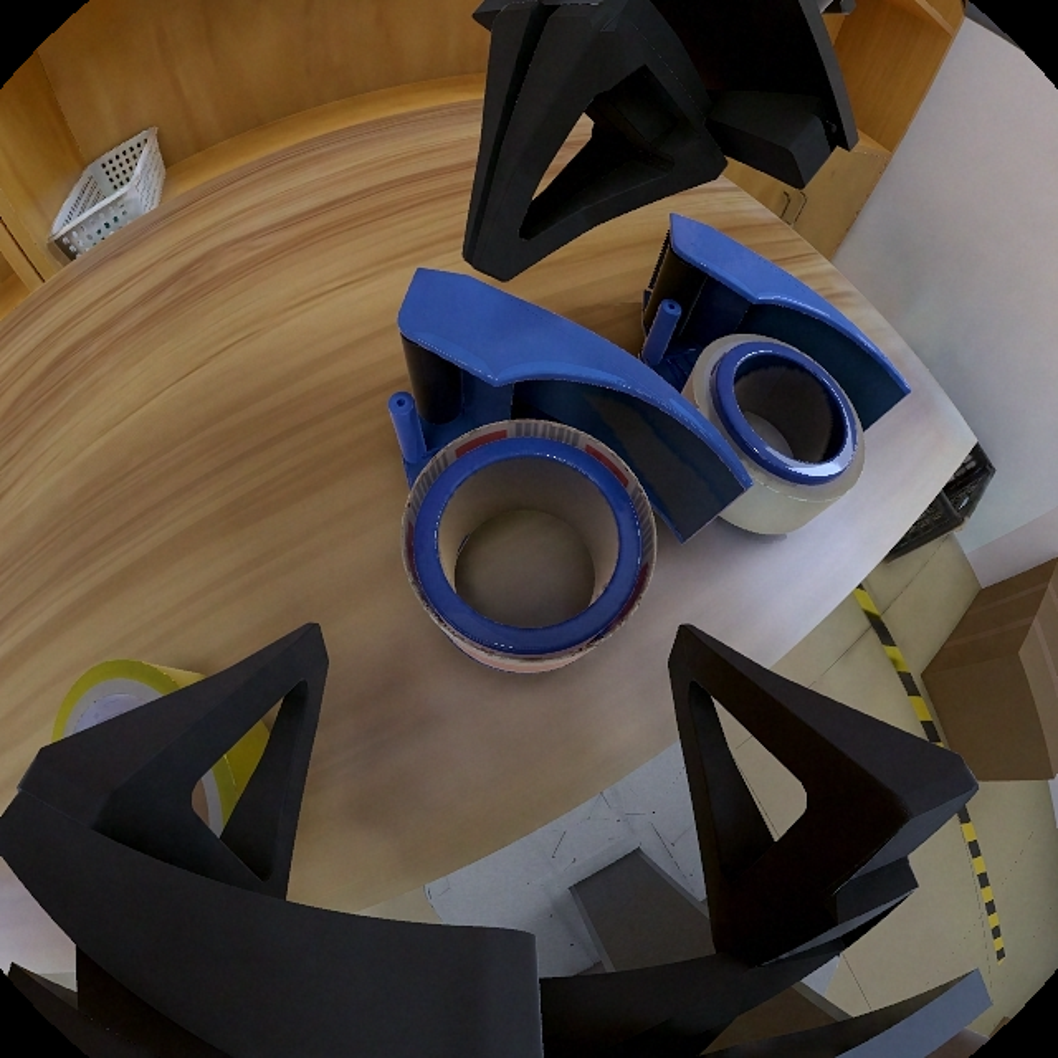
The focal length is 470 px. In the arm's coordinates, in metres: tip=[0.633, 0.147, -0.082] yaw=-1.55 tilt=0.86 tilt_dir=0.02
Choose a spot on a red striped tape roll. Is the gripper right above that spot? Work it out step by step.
Red striped tape roll: at (635, 486)
Spot straight below the gripper: (497, 653)
Error right in the image ≈ 0.043 m
Error up in the image ≈ 0.052 m
Image right, in the arm's axes = (cos(yaw), sin(yaw)) = (cos(-1.55), sin(-1.55)) = (0.021, -1.000)
Image up, in the arm's axes = (-sin(yaw), cos(yaw)) = (1.000, 0.021)
Move = error right * image right + error up * image up = 0.043 * (0.021, -1.000) + 0.052 * (1.000, 0.021) = (0.053, -0.042) m
Target = tip + move = (0.633, 0.147) + (0.053, -0.042) = (0.686, 0.105) m
Distance to move = sqrt(0.053^2 + (-0.042)^2) = 0.068 m
Lined up (within 0.02 m)? 0.068 >= 0.02, so no
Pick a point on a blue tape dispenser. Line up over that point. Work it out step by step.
Blue tape dispenser: at (797, 402)
Spot straight below the gripper: (497, 653)
Error right in the image ≈ 0.144 m
Error up in the image ≈ 0.119 m
Image right, in the arm's axes = (cos(yaw), sin(yaw)) = (cos(-1.55), sin(-1.55)) = (0.021, -1.000)
Image up, in the arm's axes = (-sin(yaw), cos(yaw)) = (1.000, 0.021)
Move = error right * image right + error up * image up = 0.144 * (0.021, -1.000) + 0.119 * (1.000, 0.021) = (0.122, -0.142) m
Target = tip + move = (0.633, 0.147) + (0.122, -0.142) = (0.755, 0.005) m
Distance to move = sqrt(0.122^2 + (-0.142)^2) = 0.187 m
Lined up before the move (within 0.02 m)? 0.187 >= 0.02, so no
